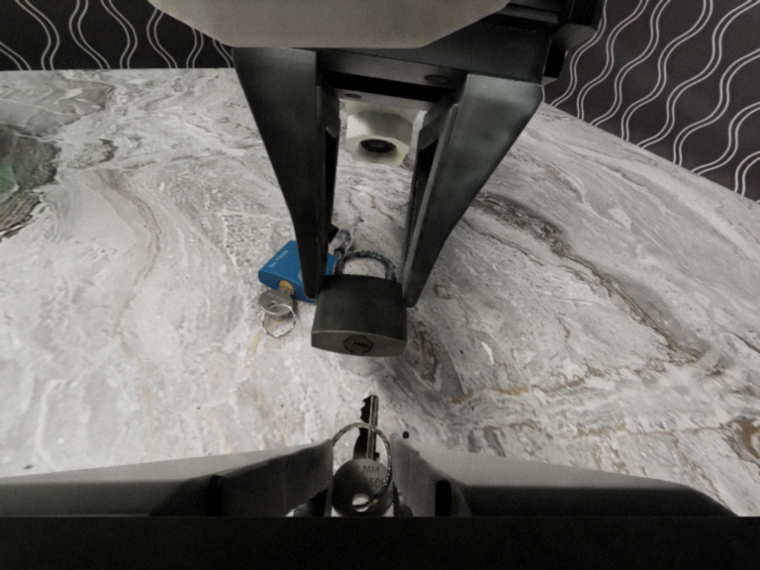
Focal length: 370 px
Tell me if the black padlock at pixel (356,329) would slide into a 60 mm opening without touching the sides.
Yes.
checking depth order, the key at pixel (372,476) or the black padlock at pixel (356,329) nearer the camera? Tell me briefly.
Pretty sure it's the key.
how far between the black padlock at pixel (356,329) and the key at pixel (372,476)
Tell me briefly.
Best guess: 43 mm.
